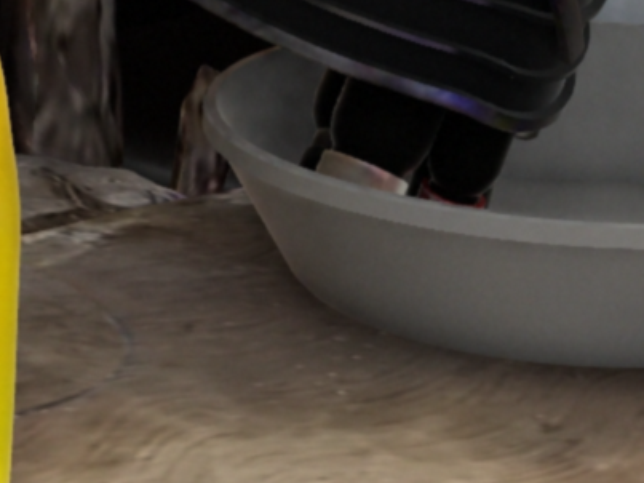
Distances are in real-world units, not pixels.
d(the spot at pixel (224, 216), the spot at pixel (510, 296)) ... 17.3 cm.
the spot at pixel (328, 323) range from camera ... 111.6 cm.
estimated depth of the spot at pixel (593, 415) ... 104.9 cm.
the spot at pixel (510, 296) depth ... 106.9 cm.
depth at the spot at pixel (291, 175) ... 108.3 cm.
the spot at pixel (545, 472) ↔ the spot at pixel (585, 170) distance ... 27.0 cm.
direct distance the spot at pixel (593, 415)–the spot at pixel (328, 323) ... 10.3 cm.
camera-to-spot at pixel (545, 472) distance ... 100.3 cm.
